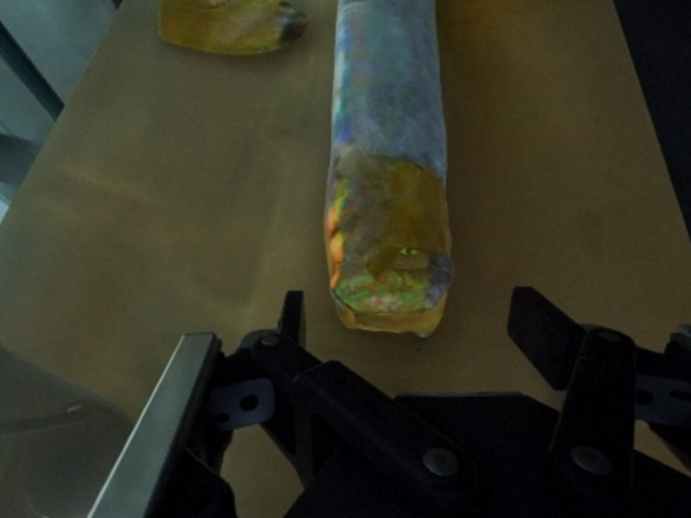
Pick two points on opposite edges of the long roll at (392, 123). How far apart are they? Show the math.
True size ~ 6.7 cm
Edges: (331, 127), (444, 120)
Apparent size = sqrt((444 - 331)**2 + (127 - 120)**2) = 113 px
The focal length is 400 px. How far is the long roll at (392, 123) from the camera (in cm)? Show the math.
Distance = focal length * true size / apparent size = 400 * 6.7 / 113 = 23.7 cm
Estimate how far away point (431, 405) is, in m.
0.092
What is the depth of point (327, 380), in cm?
8.9
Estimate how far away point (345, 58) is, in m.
0.265
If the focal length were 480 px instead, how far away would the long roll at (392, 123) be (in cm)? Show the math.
Distance = focal length * true size / apparent size = 480 * 6.7 / 113 = 28.5 cm
